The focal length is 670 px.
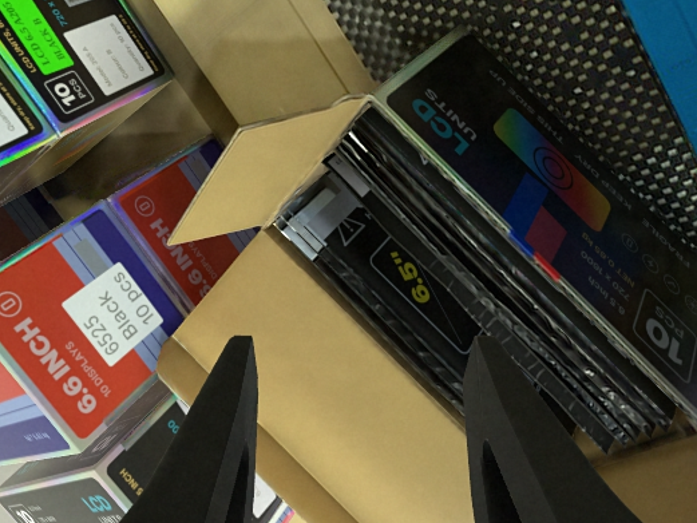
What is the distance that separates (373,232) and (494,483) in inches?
8.62

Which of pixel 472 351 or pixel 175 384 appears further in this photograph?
pixel 175 384

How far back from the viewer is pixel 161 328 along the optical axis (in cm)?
36.9

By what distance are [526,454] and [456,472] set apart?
261 mm

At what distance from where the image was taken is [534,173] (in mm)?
275

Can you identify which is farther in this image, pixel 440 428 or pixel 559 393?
pixel 440 428

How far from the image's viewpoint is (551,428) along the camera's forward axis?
0.082m

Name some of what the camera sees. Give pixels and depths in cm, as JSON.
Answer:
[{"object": "red-blue box", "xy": [58, 340], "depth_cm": 32.7}]

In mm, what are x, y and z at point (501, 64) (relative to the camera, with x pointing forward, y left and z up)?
(307, -70, 90)

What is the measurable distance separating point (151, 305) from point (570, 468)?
1.056 ft

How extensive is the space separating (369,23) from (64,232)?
19.0 centimetres

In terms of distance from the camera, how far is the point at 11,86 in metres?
0.346

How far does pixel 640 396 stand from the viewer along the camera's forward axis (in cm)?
26.0

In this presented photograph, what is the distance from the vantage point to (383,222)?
0.897 ft

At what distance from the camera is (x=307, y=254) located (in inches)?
12.06

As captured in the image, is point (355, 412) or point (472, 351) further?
point (355, 412)

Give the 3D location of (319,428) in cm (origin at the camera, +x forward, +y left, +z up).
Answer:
(34.6, 1.5, -8.6)

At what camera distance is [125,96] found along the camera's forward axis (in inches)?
15.45
